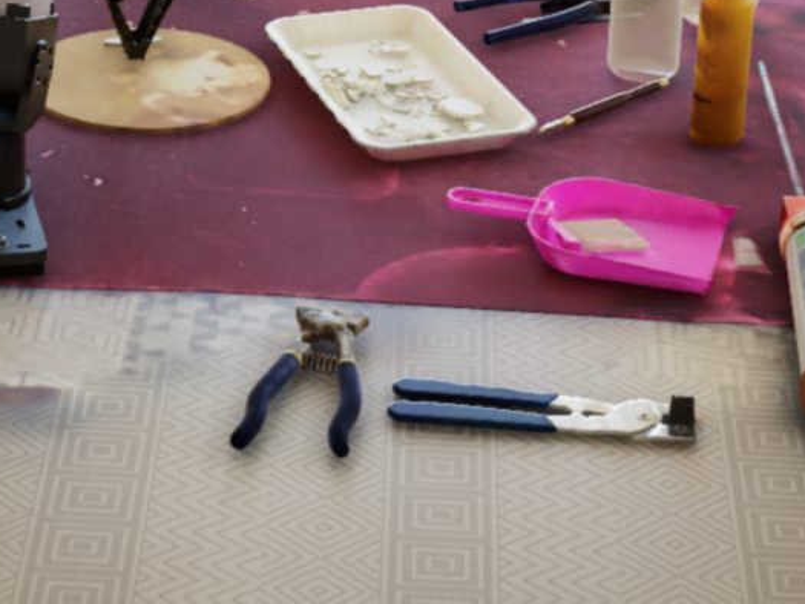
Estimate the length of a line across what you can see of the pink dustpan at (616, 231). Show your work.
True span: about 20.8 cm
Edge pixels: (448, 198), (719, 252)
Span in pixels = sqrt((719 - 448)^2 + (252 - 198)^2) = 276 px
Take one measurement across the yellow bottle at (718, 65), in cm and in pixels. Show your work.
True span: about 4.1 cm
Edge pixels: (696, 63), (747, 68)
Span in pixels = sqrt((747 - 696)^2 + (68 - 63)^2) = 51 px
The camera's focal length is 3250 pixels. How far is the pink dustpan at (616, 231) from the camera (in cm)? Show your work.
Distance from the camera = focal length * true span / span in pixels = 3250 * 20.8 / 276 = 244.9 cm
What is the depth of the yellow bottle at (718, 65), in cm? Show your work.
Distance from the camera = focal length * true span / span in pixels = 3250 * 4.1 / 51 = 261.3 cm
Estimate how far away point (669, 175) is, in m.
2.571
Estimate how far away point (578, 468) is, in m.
2.158
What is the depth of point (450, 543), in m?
2.068
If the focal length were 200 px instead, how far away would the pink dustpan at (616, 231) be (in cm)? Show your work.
Distance from the camera = focal length * true span / span in pixels = 200 * 20.8 / 276 = 15.1 cm
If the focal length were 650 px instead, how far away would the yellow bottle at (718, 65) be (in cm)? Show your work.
Distance from the camera = focal length * true span / span in pixels = 650 * 4.1 / 51 = 52.3 cm
